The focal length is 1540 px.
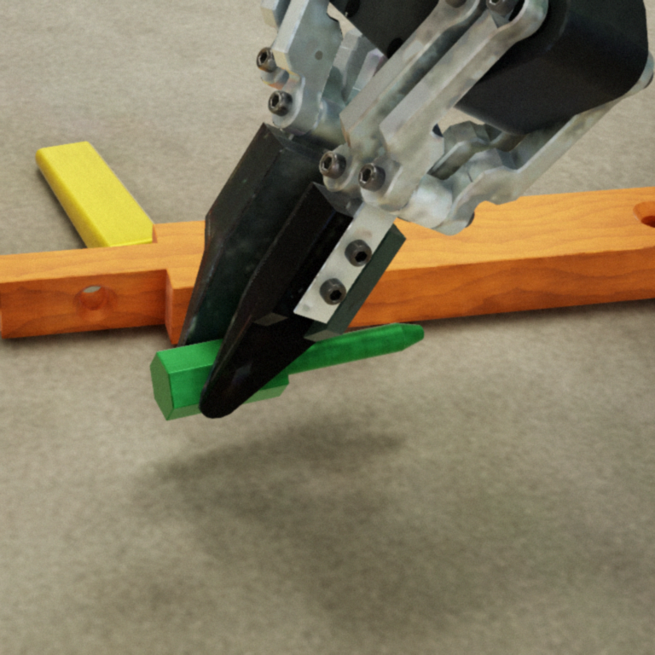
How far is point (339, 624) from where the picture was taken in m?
0.325

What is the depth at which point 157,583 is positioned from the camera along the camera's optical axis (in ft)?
1.083

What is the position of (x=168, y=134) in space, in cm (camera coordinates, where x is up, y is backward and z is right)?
(6.1, -48.4, -5.0)

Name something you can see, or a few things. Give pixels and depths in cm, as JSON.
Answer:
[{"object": "yellow block", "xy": [83, 194], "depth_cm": 43.4}]

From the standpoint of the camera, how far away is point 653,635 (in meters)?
0.330

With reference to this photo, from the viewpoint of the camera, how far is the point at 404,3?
0.307 meters

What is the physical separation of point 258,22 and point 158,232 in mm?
172

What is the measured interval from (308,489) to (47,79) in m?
0.210

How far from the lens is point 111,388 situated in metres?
0.382

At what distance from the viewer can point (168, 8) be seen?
0.557 metres

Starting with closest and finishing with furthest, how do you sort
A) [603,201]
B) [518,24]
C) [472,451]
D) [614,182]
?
1. [518,24]
2. [472,451]
3. [603,201]
4. [614,182]

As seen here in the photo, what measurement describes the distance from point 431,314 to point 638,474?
0.244 feet

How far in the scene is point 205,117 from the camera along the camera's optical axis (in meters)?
0.495

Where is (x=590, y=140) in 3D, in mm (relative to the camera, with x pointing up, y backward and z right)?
(61, -504, 86)

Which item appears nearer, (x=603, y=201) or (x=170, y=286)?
(x=170, y=286)

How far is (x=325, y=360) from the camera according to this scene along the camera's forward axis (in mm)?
356

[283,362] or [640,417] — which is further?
[640,417]

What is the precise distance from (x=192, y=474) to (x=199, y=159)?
0.471 ft
